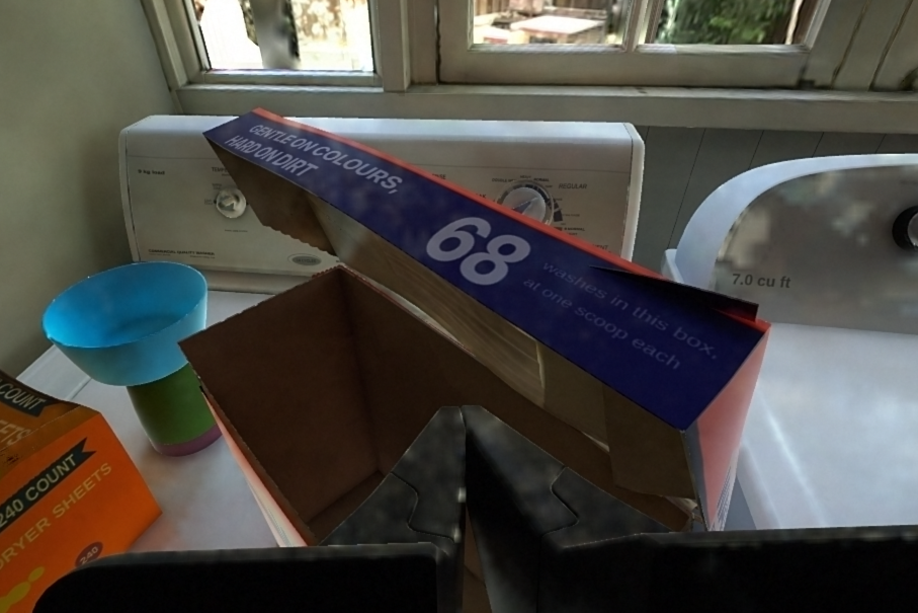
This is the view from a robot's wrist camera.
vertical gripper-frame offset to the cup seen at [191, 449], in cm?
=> 19.7 cm down.
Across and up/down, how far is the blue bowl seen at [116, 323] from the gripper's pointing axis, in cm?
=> 27.4 cm to the left, then 8.2 cm down.
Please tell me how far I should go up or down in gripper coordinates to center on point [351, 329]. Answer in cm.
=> 5.2 cm down.
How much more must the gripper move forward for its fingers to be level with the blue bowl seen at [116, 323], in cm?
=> 32.6 cm.
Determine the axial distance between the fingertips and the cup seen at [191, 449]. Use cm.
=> 30.8 cm.
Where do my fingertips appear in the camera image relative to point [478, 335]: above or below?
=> Below.
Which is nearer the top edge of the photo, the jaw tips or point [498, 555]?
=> The jaw tips.
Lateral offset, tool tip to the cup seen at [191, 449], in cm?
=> 21.5 cm to the left.
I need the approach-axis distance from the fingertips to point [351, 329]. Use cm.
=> 21.9 cm.
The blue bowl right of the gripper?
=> No.
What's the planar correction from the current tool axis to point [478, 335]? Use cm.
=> 1.8 cm to the right, then 1.6 cm down.
